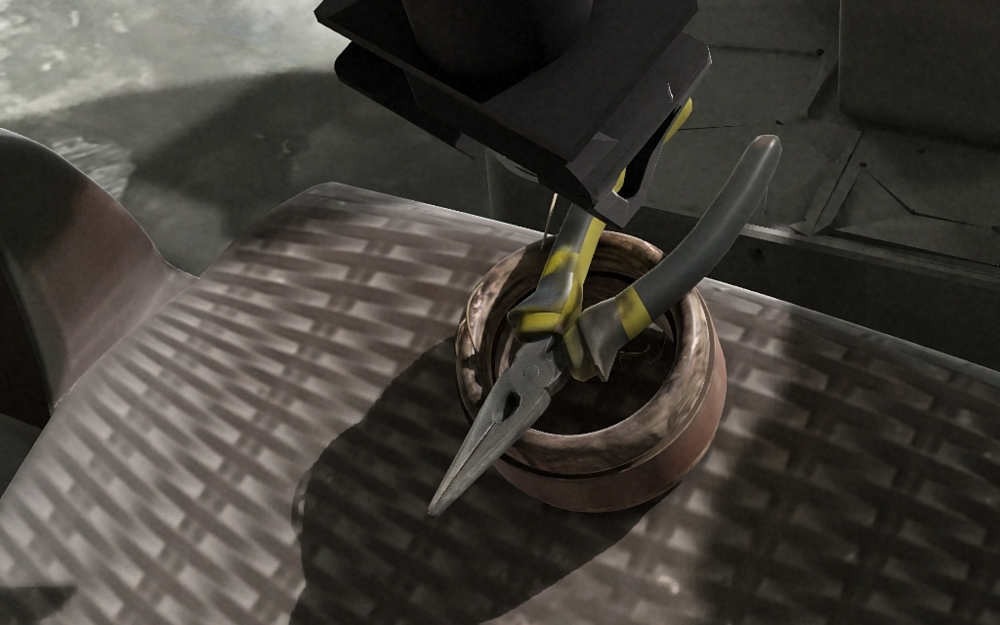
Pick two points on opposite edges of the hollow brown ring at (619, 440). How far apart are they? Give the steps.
Real size ≈ 8.9 cm
Edge pixels: (547, 503), (722, 353)
Apparent size = √((722 - 547)² + (503 - 353)²) = 230 px
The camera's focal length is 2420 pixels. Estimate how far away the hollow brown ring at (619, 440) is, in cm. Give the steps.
Distance = focal length × real size / apparent size = 2420 × 8.9 / 230 = 93.6 cm
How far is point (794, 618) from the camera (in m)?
0.903
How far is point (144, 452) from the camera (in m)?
0.972
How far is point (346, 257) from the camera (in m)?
1.025
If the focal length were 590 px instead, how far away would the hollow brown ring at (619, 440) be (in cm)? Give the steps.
Distance = focal length × real size / apparent size = 590 × 8.9 / 230 = 22.8 cm
